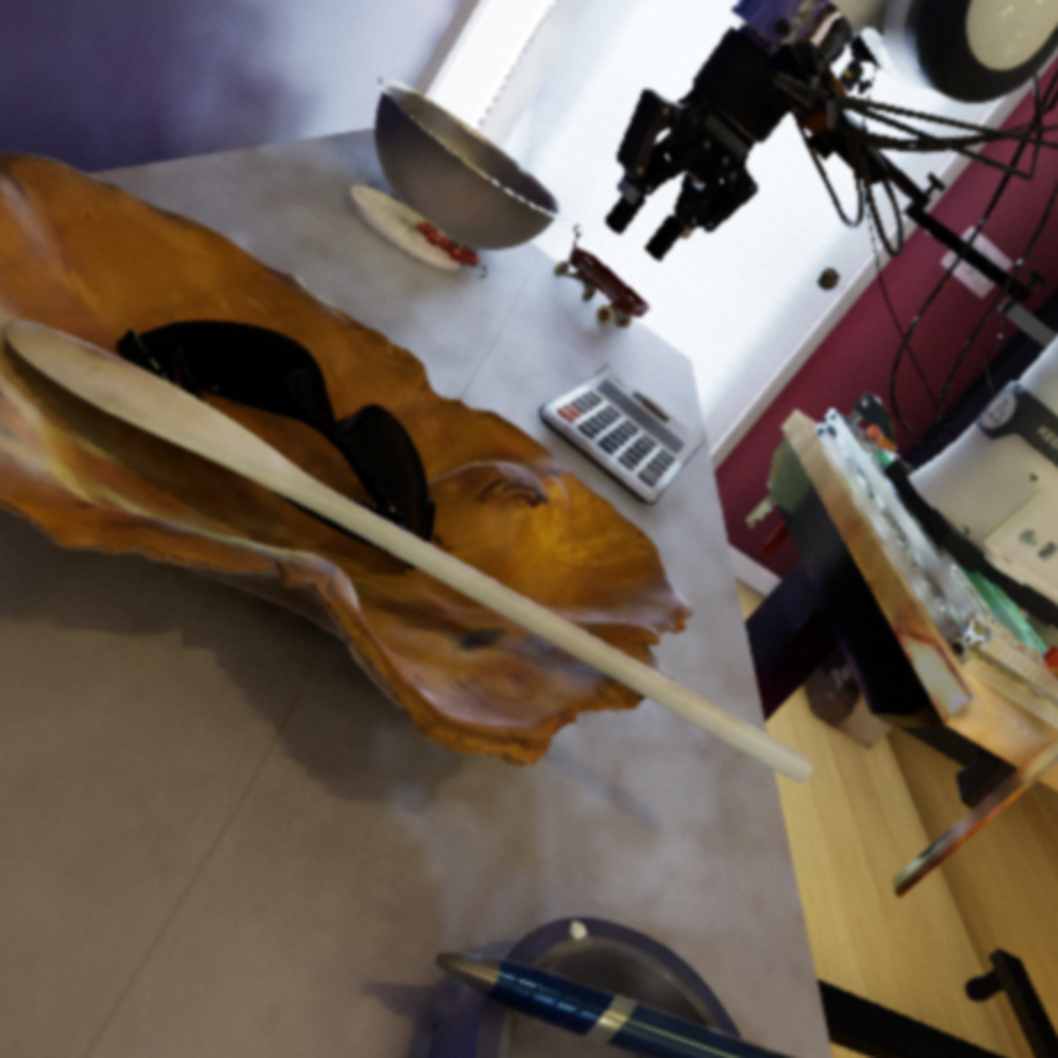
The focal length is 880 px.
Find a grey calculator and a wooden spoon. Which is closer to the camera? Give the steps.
Grey calculator: at (607, 441), depth ≈ 61.9 cm
Wooden spoon: at (159, 407), depth ≈ 28.1 cm
Compare the depths: 28.1 < 61.9
Closer to the camera: wooden spoon
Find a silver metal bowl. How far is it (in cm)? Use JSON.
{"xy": [432, 168], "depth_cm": 74.1}
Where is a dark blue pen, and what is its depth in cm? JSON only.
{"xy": [646, 1036], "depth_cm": 22.4}
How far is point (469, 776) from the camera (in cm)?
30.4
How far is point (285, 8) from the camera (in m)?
0.646
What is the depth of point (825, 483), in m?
1.020
